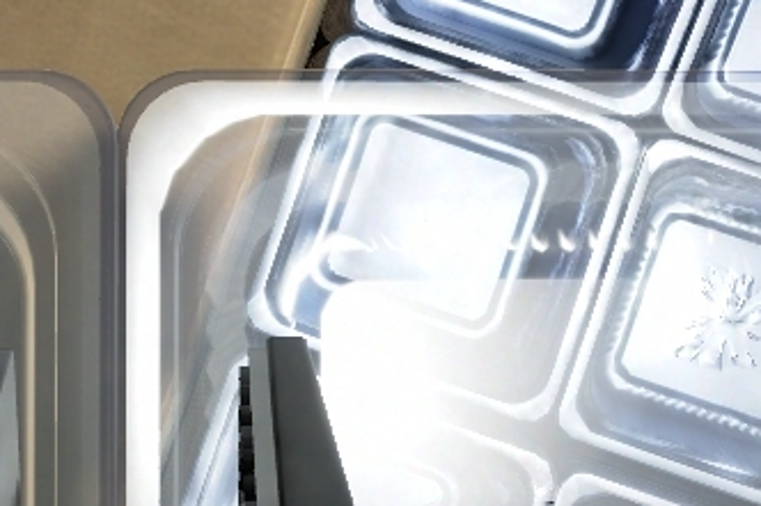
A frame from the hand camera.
The distance separating the spot at column 161, row 53 from the fingertips is 17cm.
